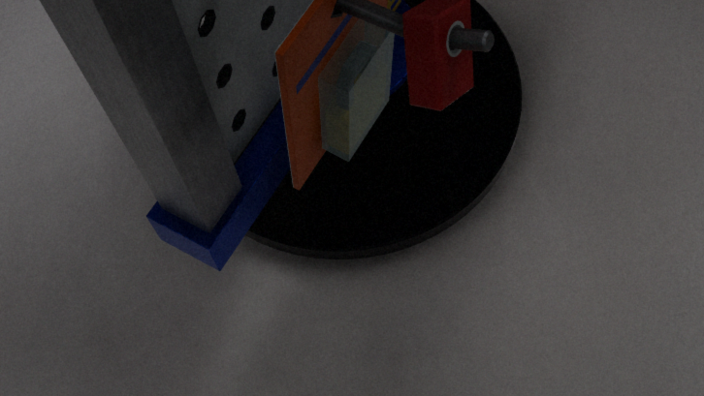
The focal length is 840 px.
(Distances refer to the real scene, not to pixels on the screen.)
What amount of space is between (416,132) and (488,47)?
15.1 cm

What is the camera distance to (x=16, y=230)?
1.147 ft

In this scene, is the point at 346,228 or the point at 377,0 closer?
the point at 377,0

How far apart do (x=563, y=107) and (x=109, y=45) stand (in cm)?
22.5

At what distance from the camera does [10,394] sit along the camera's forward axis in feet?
1.040

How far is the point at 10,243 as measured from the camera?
1.139ft

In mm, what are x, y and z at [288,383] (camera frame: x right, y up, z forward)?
(-24, -70, 312)

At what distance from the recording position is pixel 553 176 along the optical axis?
1.134 ft

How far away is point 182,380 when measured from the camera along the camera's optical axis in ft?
1.035

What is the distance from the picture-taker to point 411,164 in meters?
0.339

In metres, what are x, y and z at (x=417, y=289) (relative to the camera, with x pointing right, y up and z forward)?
(0.025, -0.036, 0.327)

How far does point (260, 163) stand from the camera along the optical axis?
0.938ft

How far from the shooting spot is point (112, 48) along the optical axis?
0.189m

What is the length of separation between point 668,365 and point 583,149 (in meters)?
0.094

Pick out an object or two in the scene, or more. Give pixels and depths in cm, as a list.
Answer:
- orange blister package (326,76): 22.5 cm
- red block (428,78): 20.2 cm

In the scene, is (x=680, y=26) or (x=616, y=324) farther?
(x=680, y=26)

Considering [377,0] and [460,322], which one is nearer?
[377,0]

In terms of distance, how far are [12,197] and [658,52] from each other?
28.8 cm
